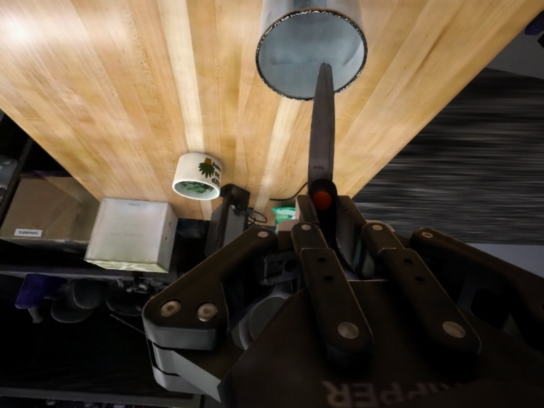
The white pot at (200,176) appears at a camera distance of 48.0 cm.
The white box at (114,246) is at a depth of 67.1 cm.
The picture puts the surface at (202,144) at a depth of 47.9 cm.
The surface at (282,149) sits 48.1 cm from the camera.
Along the camera's viewing axis, the surface at (278,113) is 39.9 cm out.
